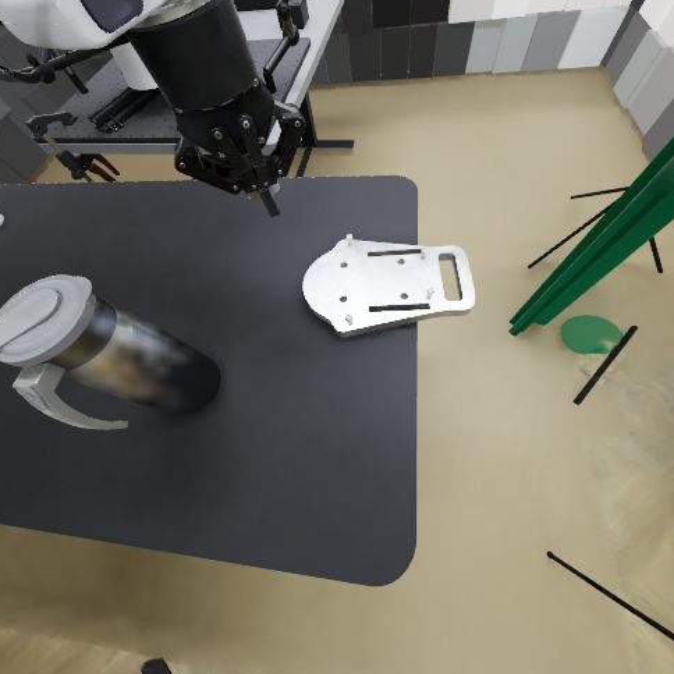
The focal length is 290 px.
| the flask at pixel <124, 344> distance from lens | 30.8 centimetres |
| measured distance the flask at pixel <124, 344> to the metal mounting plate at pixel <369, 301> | 32.1 centimetres |
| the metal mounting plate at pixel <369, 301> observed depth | 47.0 centimetres |
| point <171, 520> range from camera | 40.5 centimetres |
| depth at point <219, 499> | 40.6 centimetres |
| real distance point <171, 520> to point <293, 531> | 16.3 centimetres |
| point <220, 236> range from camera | 61.0 centimetres |
